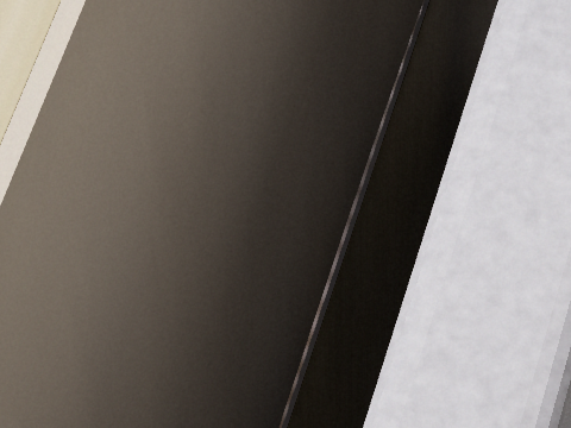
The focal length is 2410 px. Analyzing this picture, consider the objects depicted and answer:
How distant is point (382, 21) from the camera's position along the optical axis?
95.4cm

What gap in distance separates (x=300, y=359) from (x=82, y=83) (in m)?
0.449

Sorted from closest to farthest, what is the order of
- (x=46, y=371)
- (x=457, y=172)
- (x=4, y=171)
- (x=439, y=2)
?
(x=4, y=171) → (x=457, y=172) → (x=46, y=371) → (x=439, y=2)

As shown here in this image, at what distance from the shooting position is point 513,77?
53.9 centimetres

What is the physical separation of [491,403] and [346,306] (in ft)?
1.804

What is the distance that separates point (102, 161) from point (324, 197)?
36.1 cm

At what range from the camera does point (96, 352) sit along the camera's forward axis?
24.00 inches

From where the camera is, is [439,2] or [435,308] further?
[439,2]

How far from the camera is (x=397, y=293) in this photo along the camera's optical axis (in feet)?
4.034

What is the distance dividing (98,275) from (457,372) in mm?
120

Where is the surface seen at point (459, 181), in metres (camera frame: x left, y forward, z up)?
(-0.038, 0.527, 0.007)

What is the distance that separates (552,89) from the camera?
1.763 ft

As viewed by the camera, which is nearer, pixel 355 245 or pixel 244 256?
pixel 244 256

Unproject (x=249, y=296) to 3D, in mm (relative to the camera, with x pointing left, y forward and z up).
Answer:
(12, 810, -28)

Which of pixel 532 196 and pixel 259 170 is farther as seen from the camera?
pixel 259 170

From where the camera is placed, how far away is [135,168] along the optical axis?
0.600m

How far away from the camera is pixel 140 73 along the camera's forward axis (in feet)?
1.906

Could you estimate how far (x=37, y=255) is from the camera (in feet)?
1.738

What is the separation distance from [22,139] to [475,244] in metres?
0.100

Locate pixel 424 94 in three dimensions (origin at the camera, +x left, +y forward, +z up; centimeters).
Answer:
(-6.5, 112.9, 5.6)

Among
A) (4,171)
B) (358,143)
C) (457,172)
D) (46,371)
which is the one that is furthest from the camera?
(358,143)

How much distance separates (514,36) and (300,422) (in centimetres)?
47.5

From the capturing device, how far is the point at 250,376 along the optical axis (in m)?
0.855
